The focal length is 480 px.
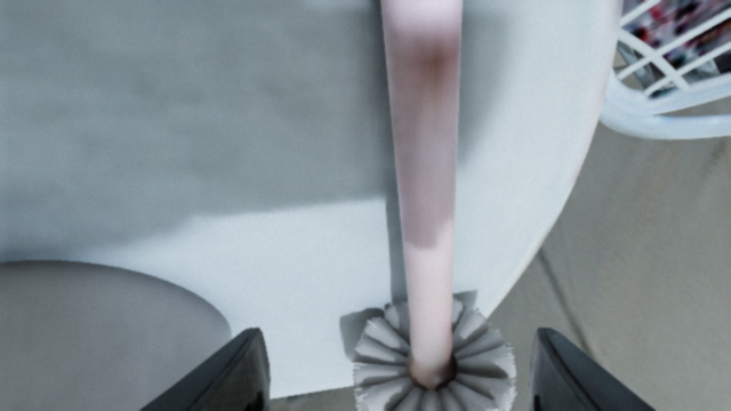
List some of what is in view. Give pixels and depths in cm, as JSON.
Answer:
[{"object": "white lattice", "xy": [625, 114], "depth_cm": 27.9}, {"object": "pink handled brush", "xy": [416, 371], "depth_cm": 21.5}]

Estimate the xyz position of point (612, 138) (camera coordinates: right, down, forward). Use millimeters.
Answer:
(306, -83, 593)

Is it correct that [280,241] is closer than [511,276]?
Yes

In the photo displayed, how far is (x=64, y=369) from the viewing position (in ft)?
0.522

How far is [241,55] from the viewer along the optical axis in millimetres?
133

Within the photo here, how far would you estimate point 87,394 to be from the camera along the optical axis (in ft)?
0.515

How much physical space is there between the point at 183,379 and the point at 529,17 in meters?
0.128

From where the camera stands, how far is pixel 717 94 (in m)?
0.275

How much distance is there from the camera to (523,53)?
0.481 feet

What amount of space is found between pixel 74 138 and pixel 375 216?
106 mm

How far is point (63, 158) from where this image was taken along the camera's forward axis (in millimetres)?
151

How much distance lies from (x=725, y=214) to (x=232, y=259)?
52.7 centimetres

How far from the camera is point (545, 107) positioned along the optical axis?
6.57 inches

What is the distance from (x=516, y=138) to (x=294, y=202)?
8.5cm

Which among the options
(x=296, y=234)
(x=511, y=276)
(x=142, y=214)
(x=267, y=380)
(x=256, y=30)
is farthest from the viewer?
(x=511, y=276)

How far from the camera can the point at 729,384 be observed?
0.401 meters

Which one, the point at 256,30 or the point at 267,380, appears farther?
the point at 256,30

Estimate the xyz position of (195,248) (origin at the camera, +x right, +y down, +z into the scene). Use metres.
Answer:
(-0.068, 0.017, 0.192)
